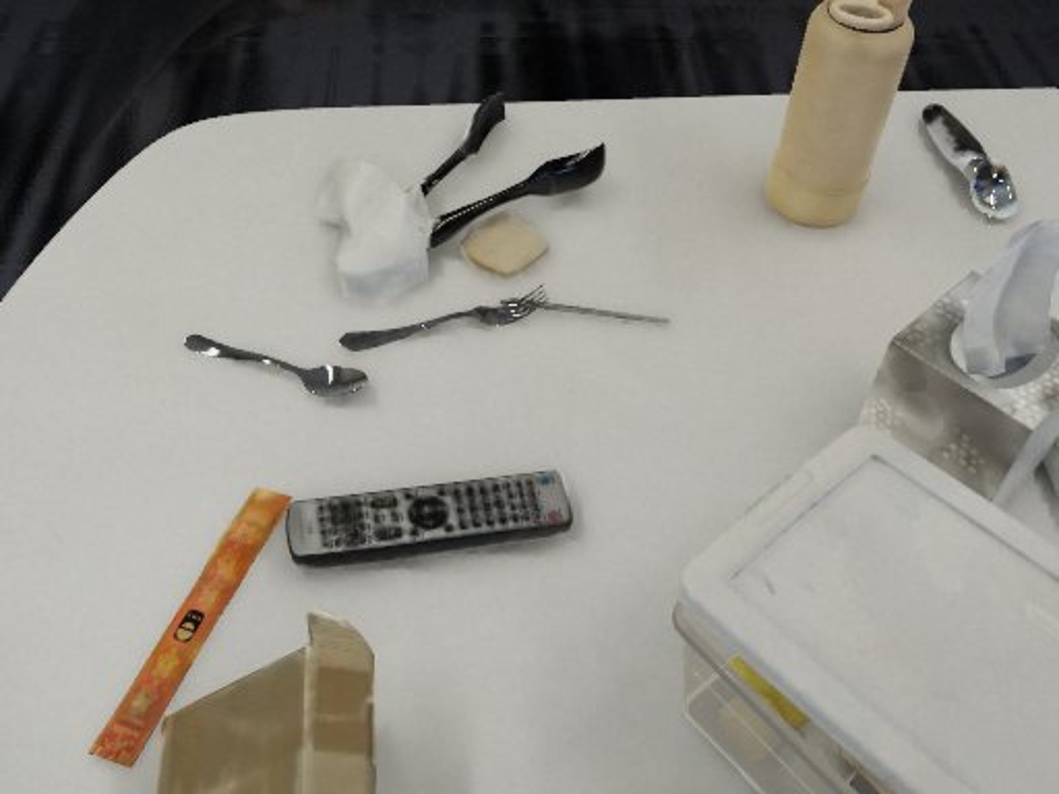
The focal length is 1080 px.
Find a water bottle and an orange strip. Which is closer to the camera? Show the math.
Water bottle: pixel (824, 100), depth ≈ 93.7 cm
Orange strip: pixel (243, 540), depth ≈ 77.8 cm
Comparison: 77.8 < 93.7
Closer to the camera: orange strip
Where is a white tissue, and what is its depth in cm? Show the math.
Pixel: (375, 251)
Opposite edges: (343, 236), (427, 207)
Size in pixels = √((427 - 343)² + (236 - 207)²) = 89 px
Real size ≈ 8.1 cm
Distance = focal length · real size / size in pixels = 1080 · 8.1 / 89 = 98.3 cm
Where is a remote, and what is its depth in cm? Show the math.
Pixel: (536, 513)
Opposite edges: (287, 537), (570, 503)
Size in pixels = √((570 - 287)² + (537 - 503)²) = 285 px
Real size ≈ 20.4 cm
Distance = focal length · real size / size in pixels = 1080 · 20.4 / 285 = 77.3 cm
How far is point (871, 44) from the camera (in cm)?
89.1
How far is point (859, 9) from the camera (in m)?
0.859
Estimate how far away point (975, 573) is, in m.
0.648
